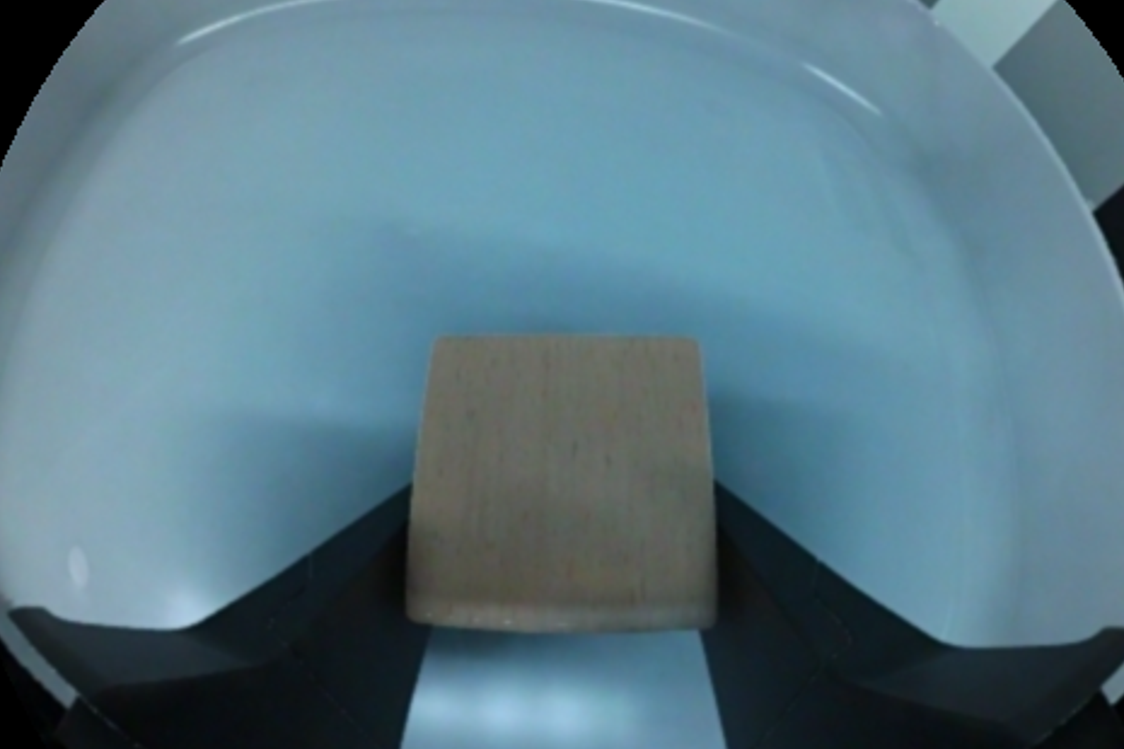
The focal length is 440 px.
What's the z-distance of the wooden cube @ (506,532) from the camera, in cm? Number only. 6
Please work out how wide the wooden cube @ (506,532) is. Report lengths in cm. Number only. 4
